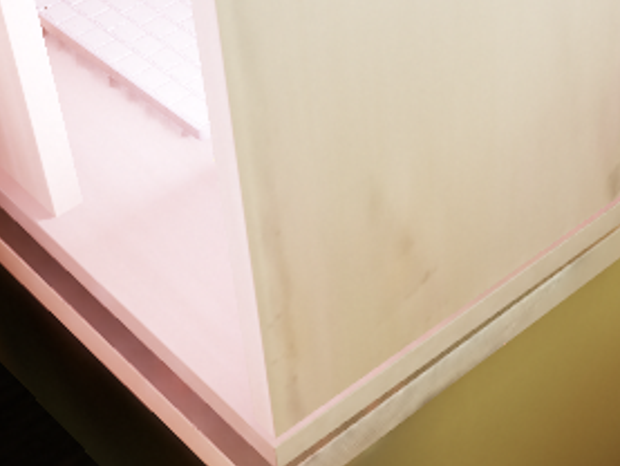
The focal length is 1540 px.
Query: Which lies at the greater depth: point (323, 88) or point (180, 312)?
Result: Of point (323, 88) and point (180, 312), the more distant from the viewpoint is point (180, 312).
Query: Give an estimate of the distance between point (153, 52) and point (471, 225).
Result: The actual distance between point (153, 52) and point (471, 225) is close to 29 cm.
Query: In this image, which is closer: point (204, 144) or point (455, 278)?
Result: Looking at point (204, 144) and point (455, 278), the camera sits closer to point (455, 278).
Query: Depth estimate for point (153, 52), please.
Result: Along the camera's viewing axis, point (153, 52) is 98 cm out.
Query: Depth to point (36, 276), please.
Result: The estimated depth of point (36, 276) from the camera is 89 cm.
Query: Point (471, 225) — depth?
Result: The estimated depth of point (471, 225) from the camera is 79 cm.
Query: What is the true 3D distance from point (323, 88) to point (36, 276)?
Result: Measured in 3D, the distance from point (323, 88) to point (36, 276) is 30 cm.
